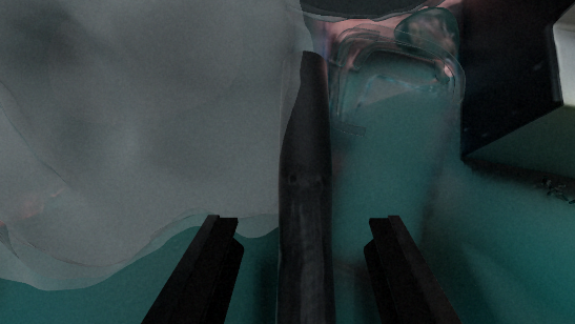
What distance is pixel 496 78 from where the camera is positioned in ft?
0.495

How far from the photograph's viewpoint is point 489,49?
166 millimetres

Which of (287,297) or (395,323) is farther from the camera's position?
(287,297)

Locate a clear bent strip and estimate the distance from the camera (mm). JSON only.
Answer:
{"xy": [333, 78], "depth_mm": 187}

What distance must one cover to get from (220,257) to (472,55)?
0.250m

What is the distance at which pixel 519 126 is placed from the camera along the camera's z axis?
123 mm

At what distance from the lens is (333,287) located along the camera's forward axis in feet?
0.442

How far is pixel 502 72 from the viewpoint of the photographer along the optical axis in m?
0.146

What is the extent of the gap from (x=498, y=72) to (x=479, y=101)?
2.2 cm

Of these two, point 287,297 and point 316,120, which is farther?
point 316,120

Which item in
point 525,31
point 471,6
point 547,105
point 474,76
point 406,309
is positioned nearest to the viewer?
point 406,309

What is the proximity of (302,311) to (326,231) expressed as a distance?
45mm

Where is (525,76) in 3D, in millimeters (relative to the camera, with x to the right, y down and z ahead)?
(145, -52, 127)

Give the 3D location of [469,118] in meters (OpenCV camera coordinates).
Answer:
(0.149, -0.036, 0.173)

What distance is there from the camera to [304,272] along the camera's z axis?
0.129 m

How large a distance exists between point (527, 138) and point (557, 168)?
0.059 m

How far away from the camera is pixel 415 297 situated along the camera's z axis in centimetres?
6.1

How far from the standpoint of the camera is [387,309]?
72 mm
